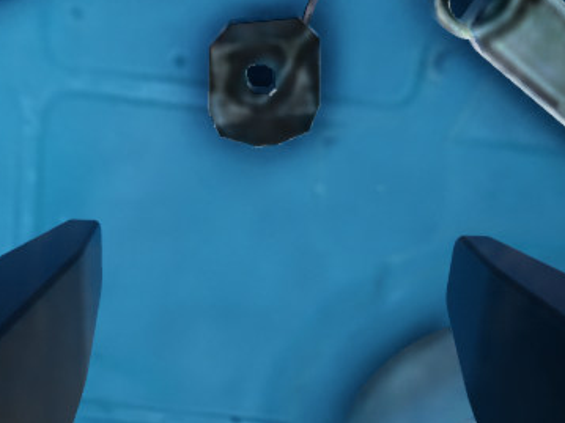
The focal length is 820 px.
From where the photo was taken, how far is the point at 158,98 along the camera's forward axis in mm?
194

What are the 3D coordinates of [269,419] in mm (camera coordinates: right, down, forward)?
(-4, 58, 234)

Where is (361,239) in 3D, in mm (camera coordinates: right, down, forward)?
(20, 7, 212)

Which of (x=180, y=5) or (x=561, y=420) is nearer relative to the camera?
(x=561, y=420)

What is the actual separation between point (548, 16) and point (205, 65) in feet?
0.250

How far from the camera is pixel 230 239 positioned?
0.690 feet

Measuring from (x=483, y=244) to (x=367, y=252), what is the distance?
0.360 ft

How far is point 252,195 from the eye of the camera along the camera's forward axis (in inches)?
8.09

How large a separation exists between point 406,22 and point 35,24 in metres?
0.086

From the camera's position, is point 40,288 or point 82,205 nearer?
point 40,288

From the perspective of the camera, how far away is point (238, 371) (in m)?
0.227

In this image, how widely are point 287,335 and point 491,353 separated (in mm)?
130

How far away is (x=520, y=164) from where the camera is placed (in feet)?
0.676

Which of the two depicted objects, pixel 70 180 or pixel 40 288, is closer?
pixel 40 288

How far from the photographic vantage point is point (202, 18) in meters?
0.186

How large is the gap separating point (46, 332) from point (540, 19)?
0.138 metres

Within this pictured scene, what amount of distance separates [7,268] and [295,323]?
0.469 ft

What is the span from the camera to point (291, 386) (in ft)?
0.753

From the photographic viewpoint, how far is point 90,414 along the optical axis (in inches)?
9.06

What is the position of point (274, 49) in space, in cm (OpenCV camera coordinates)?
(-0.2, -3.7, 18.4)

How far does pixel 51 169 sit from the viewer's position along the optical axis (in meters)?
0.199
